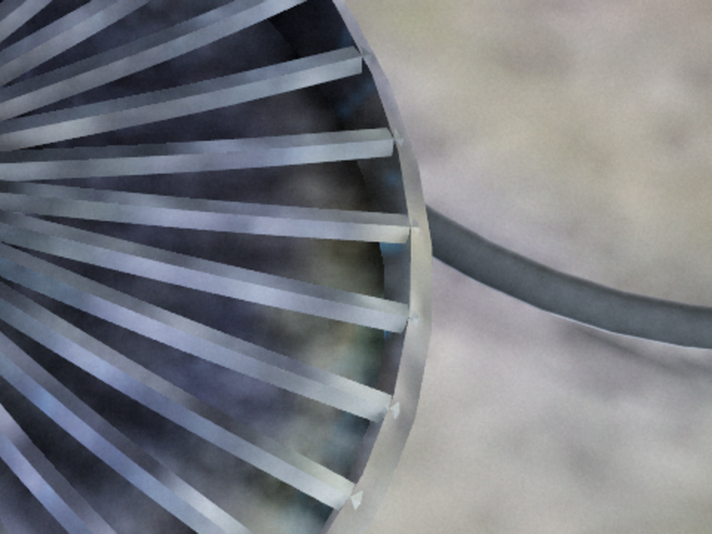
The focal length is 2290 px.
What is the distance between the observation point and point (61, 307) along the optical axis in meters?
0.378

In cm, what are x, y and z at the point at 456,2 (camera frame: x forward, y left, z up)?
(49.7, -2.2, 5.8)

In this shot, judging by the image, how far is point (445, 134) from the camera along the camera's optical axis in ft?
1.564

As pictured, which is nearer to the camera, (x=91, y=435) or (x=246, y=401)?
(x=91, y=435)

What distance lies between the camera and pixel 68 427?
0.339m

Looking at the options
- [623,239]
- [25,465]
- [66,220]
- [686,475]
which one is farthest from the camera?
[623,239]

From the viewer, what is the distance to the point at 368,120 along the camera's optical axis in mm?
396

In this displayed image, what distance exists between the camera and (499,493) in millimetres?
431

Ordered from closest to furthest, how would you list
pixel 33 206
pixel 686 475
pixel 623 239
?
pixel 33 206, pixel 686 475, pixel 623 239

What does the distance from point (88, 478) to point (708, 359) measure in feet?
0.477

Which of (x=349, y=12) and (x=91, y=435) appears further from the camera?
(x=349, y=12)

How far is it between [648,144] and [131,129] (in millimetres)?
129

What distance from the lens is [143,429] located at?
0.367 meters

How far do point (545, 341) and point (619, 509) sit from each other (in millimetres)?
38

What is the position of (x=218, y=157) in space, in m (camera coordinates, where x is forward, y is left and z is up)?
(0.368, 0.022, 0.018)

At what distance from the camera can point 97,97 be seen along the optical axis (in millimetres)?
403

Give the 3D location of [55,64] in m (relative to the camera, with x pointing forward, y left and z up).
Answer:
(0.406, 0.053, 0.036)

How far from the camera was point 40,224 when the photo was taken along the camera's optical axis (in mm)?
353

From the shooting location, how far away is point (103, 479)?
36.2 centimetres

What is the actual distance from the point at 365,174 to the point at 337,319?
41mm

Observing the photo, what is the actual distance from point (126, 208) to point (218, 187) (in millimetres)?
39

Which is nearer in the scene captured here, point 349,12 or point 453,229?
point 349,12

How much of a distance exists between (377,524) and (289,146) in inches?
3.35
